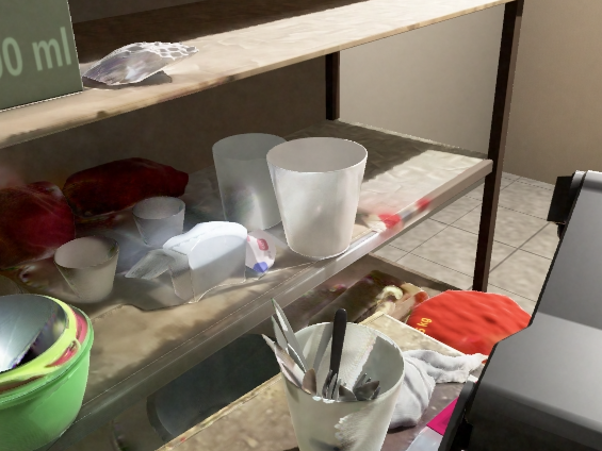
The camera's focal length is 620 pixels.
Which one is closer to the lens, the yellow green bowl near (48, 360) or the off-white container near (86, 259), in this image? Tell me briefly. The yellow green bowl is closer.
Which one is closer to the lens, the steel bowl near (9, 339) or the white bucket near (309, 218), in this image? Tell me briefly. The steel bowl is closer.
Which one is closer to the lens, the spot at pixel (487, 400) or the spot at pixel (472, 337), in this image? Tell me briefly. The spot at pixel (487, 400) is closer.
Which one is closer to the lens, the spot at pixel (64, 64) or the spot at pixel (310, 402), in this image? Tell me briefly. The spot at pixel (310, 402) is closer.
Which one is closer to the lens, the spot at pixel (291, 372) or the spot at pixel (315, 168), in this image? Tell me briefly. The spot at pixel (291, 372) is closer.
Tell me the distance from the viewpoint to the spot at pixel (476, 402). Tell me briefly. 30.6 cm, roughly.
